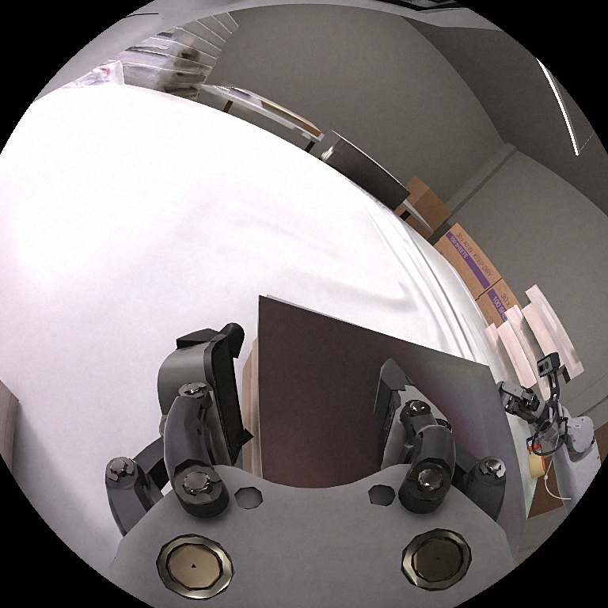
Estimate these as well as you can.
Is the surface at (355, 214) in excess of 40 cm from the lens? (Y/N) Y
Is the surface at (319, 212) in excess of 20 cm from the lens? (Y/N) Y
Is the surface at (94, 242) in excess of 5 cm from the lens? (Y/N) Y
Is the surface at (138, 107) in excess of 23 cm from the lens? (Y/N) Y
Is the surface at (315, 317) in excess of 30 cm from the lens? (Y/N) N
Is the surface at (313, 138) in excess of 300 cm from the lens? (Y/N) N
